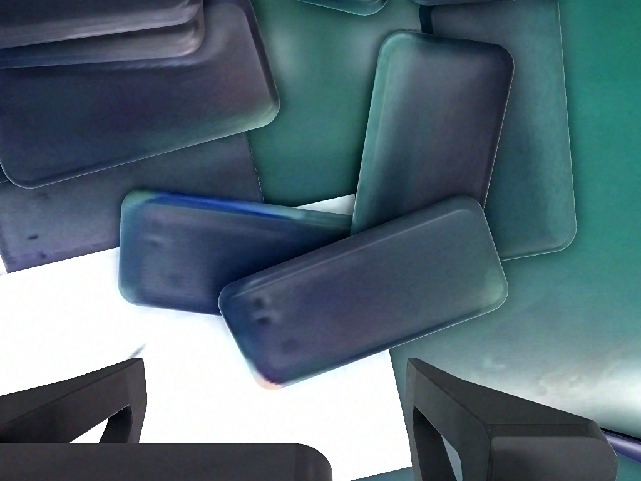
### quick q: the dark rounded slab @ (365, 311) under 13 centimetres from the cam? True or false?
false

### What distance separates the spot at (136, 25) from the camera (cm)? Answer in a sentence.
The spot at (136, 25) sits 25.7 centimetres from the camera.

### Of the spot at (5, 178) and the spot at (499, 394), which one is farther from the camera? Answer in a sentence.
Out of the spot at (499, 394) and the spot at (5, 178), the one further from the camera is the spot at (5, 178).

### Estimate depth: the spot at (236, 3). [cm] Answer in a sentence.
The spot at (236, 3) lies at roughly 26.8 centimetres from the camera.

